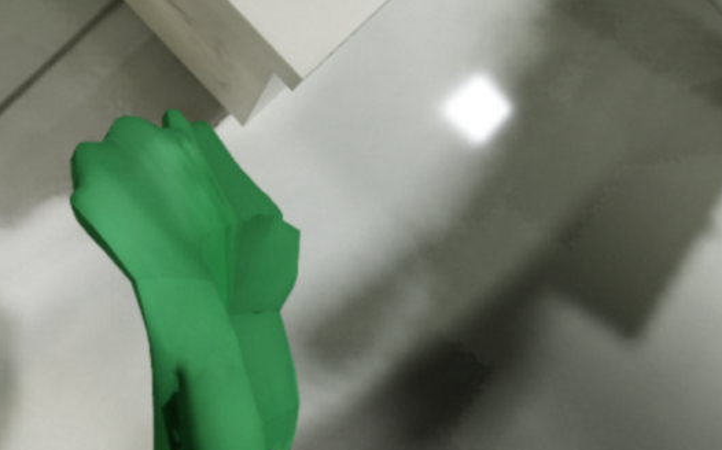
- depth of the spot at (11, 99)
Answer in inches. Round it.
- roughly 25 inches
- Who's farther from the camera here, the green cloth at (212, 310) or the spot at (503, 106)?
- the spot at (503, 106)
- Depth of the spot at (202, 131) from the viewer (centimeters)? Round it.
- roughly 25 centimeters
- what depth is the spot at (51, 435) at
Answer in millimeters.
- roughly 646 millimeters
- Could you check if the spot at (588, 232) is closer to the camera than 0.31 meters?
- no
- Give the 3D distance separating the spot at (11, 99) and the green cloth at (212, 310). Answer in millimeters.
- roughly 583 millimeters
